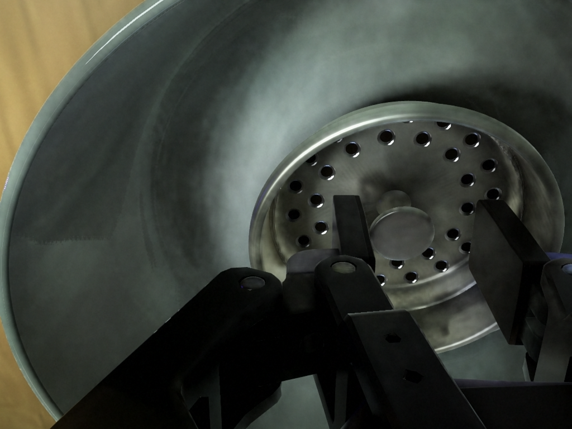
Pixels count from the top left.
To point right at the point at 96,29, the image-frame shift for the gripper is up.
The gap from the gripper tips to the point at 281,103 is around 5cm.
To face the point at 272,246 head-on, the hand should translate 4cm to the left and 1cm down.
